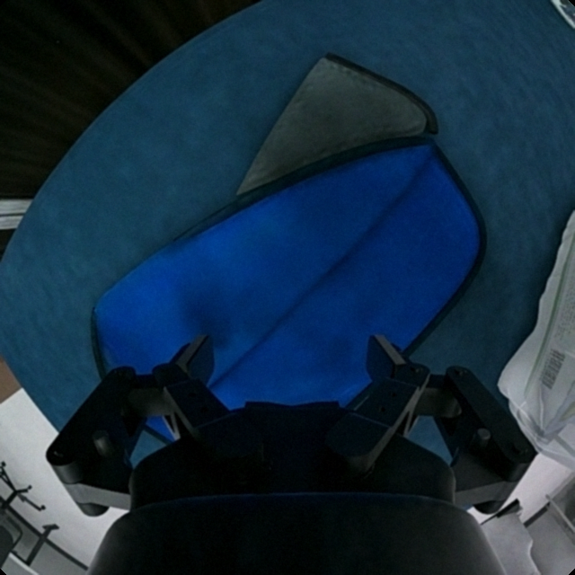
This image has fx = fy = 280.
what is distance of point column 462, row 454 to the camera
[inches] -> I'd estimate 2.4 inches.
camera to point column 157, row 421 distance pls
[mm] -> Estimated at 187 millimetres.
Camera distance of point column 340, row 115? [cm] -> It's about 14.4 centimetres away.
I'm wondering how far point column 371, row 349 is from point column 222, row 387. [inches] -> Looks like 4.1 inches.
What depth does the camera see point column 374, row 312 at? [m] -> That's 0.167 metres.
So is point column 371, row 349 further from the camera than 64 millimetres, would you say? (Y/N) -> Y
